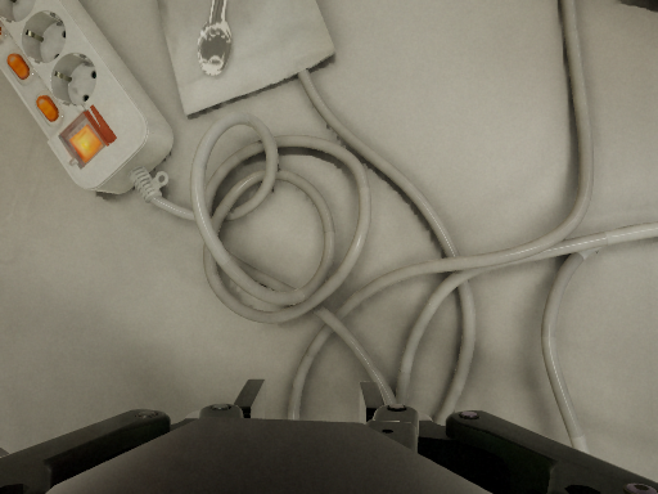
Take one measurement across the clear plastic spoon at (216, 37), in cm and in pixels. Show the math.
Real size ≈ 2.4 cm
Edge pixels: (199, 37), (231, 37)
Size in pixels = 231 - 199 = 32 px
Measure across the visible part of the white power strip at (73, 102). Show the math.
Real size ≈ 7.8 cm
Edge pixels: (41, 127), (125, 65)
Size in pixels = sqrt((125 - 41)^2 + (127 - 65)^2) = 104 px
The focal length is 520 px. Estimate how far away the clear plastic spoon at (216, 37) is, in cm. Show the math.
Depth = focal length * real size / size in pixels = 520 * 2.4 / 32 = 39.0 cm
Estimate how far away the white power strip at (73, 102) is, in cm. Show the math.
Depth = focal length * real size / size in pixels = 520 * 7.8 / 104 = 39.0 cm
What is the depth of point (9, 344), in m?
0.44
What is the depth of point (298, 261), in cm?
37.7
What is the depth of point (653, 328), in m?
0.32
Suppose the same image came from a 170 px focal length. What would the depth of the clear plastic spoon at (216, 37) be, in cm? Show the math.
Depth = focal length * real size / size in pixels = 170 * 2.4 / 32 = 12.8 cm
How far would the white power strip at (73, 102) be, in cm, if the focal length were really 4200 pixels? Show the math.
Depth = focal length * real size / size in pixels = 4200 * 7.8 / 104 = 315.0 cm
